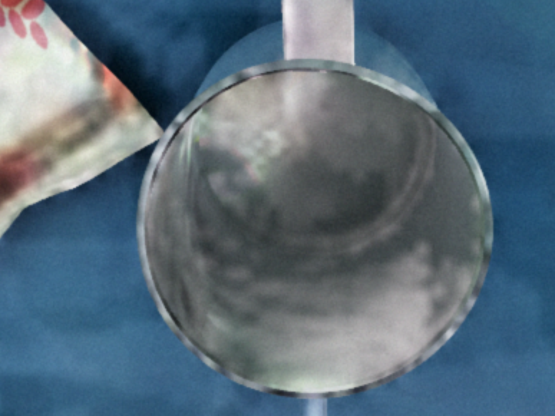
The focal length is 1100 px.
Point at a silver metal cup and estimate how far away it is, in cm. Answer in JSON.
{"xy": [276, 258], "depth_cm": 27.9}
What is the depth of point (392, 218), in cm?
28.6
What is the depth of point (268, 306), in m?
0.246
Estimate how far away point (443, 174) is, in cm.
25.3
